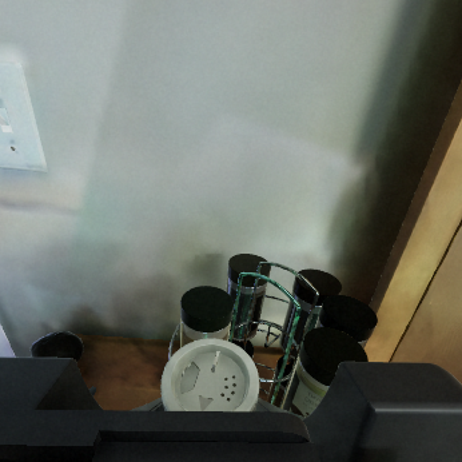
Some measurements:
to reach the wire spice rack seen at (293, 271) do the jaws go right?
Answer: yep
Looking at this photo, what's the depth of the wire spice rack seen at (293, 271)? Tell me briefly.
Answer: 22.8 centimeters.
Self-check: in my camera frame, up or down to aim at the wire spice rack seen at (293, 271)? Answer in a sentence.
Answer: The gripper should go up.
